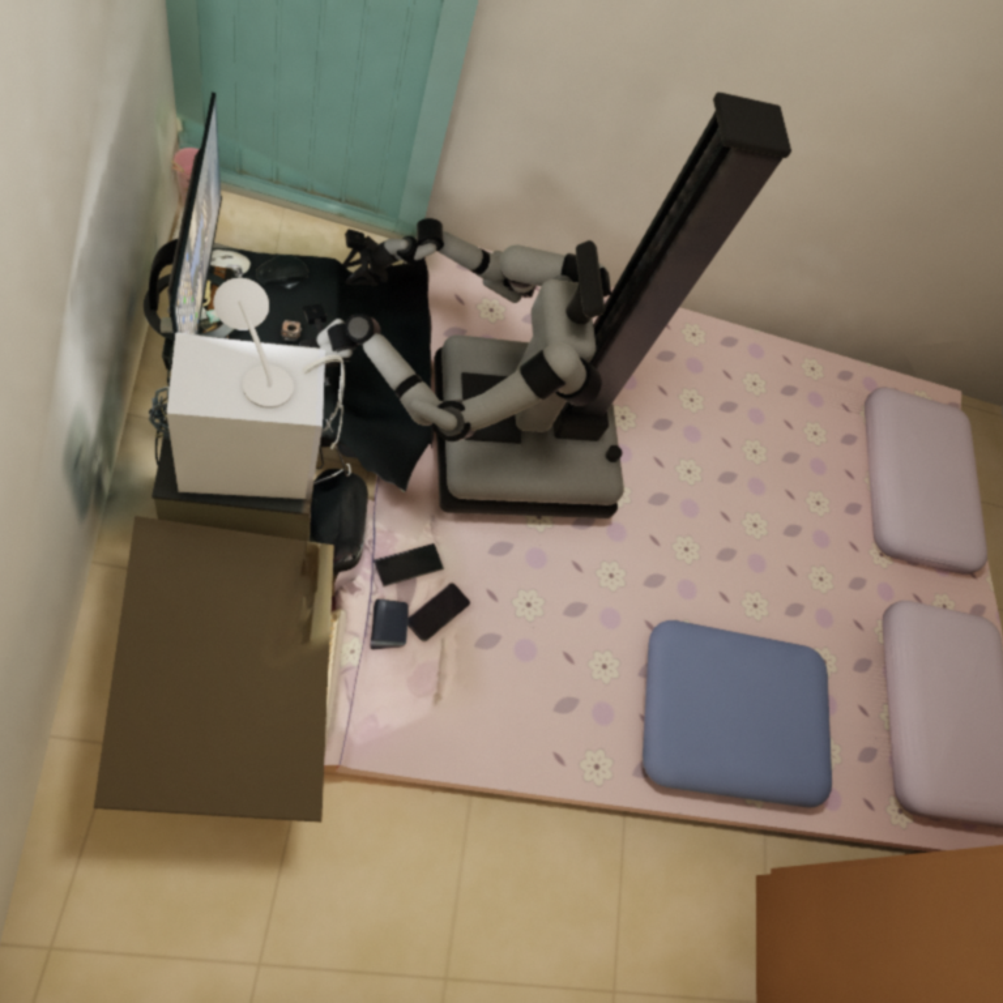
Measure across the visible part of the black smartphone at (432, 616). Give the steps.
Actual size: about 16.2 cm
Opposite edges: (414, 632), (461, 591)
Size in the image = sqrt((461 - 414)^2 + (632 - 591)^2) = 62 px
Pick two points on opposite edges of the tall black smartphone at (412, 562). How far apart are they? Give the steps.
Actual size: about 16.2 cm
Opposite edges: (378, 573), (438, 555)
Size in the image = sqrt((438 - 378)^2 + (573 - 555)^2) = 63 px
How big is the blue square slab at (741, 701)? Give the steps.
Actual size: about 43.5 cm
Opposite edges: (728, 796), (751, 634)
Size in the image = sqrt((751 - 728)^2 + (796 - 634)^2) = 164 px
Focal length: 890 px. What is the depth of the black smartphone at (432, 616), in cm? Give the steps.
Distance = focal length * actual size / size in the image = 890 * 16.2 / 62 = 232.5 cm
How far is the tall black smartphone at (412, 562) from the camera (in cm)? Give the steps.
Distance = focal length * actual size / size in the image = 890 * 16.2 / 63 = 228.9 cm
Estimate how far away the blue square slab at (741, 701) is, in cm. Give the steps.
Distance = focal length * actual size / size in the image = 890 * 43.5 / 164 = 236.1 cm
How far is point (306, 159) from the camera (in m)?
2.52
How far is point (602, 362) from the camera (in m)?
2.08
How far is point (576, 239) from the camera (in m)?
2.76
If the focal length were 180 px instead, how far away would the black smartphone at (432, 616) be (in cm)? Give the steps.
Distance = focal length * actual size / size in the image = 180 * 16.2 / 62 = 47.0 cm
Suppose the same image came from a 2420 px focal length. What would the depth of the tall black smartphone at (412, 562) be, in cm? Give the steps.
Distance = focal length * actual size / size in the image = 2420 * 16.2 / 63 = 622.3 cm
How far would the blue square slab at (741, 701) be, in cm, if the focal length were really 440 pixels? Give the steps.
Distance = focal length * actual size / size in the image = 440 * 43.5 / 164 = 116.7 cm
